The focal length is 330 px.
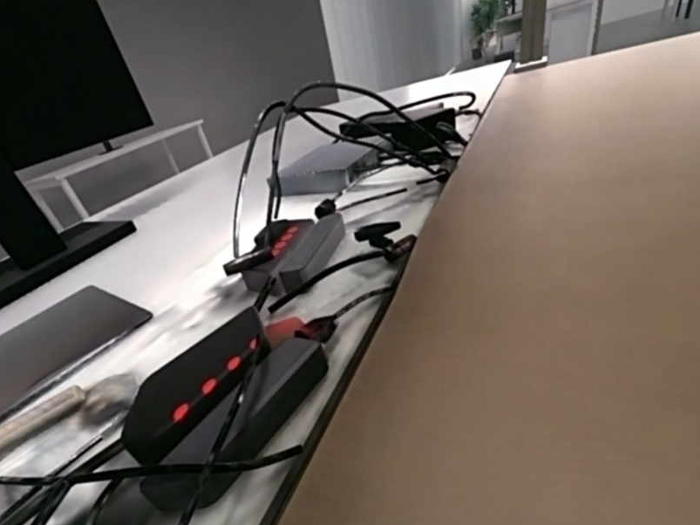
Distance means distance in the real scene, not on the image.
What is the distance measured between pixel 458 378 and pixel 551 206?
0.169 metres

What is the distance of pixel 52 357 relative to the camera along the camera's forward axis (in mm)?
218

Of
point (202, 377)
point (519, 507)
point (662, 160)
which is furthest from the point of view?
point (662, 160)

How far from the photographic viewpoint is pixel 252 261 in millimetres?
237

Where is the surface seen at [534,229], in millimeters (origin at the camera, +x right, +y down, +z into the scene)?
(110, -22, 236)

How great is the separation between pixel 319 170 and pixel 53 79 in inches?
15.73

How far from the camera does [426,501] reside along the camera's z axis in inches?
4.32

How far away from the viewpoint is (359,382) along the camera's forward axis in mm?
152

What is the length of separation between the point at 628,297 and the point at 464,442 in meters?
0.108

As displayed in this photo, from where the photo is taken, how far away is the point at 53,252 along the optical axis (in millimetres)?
384

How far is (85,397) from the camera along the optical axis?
0.570 feet

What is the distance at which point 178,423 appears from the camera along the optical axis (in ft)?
0.433

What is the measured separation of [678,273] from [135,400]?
26.5 centimetres

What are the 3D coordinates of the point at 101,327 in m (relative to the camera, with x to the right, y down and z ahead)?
(-0.219, 0.055, 0.244)

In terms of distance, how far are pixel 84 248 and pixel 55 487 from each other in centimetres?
40.2

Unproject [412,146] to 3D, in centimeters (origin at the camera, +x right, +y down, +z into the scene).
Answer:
(7.1, -16.6, 48.9)

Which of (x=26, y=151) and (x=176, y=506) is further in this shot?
(x=26, y=151)

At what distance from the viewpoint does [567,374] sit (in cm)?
14.3

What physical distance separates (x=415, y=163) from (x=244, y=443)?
0.975 feet

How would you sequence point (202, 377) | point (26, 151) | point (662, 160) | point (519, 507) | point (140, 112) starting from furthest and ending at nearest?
point (140, 112)
point (26, 151)
point (662, 160)
point (202, 377)
point (519, 507)

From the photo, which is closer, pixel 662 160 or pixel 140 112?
pixel 662 160

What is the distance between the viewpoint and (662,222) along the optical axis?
0.719ft

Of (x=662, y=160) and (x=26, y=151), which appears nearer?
(x=662, y=160)
